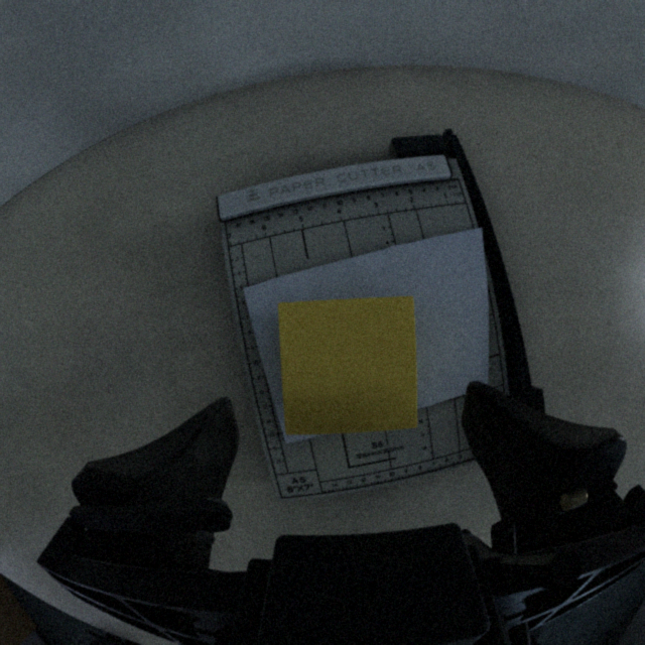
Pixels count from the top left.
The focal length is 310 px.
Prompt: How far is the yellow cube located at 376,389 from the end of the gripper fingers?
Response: Distance from the claw tips to the yellow cube located at 376,389 is estimated at 19 millimetres.

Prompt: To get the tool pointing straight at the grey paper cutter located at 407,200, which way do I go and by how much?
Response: Centering the claw on the grey paper cutter located at 407,200 means moving it 42 millimetres right and 90 millimetres up.

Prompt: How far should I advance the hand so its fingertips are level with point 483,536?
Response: Ignoring sideways offset, point 483,536 is ahead of the fingertips along the gripper's pointing direction by 50 millimetres.

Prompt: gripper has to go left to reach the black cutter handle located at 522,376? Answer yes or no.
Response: no

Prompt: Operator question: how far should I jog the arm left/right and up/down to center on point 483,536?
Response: Aiming the tool tip at point 483,536 without moving forward requires 142 millimetres right and 193 millimetres down.

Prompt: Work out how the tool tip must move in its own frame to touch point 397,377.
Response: The arm brings its fingertips to point 397,377 by translating the gripper 21 millimetres right, 8 millimetres up and 16 millimetres forward.

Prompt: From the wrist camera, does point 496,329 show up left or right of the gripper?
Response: The side of the gripper that point 496,329 is on is the right.

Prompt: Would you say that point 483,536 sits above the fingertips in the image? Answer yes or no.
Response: No.

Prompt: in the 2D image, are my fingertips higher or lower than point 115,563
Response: In the 2D image, the fingertips appear higher than point 115,563.

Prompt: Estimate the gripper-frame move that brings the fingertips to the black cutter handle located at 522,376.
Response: Using the gripper's own axes, the move from the fingertips to the black cutter handle located at 522,376 is 124 millimetres right, 20 millimetres down and 62 millimetres forward.

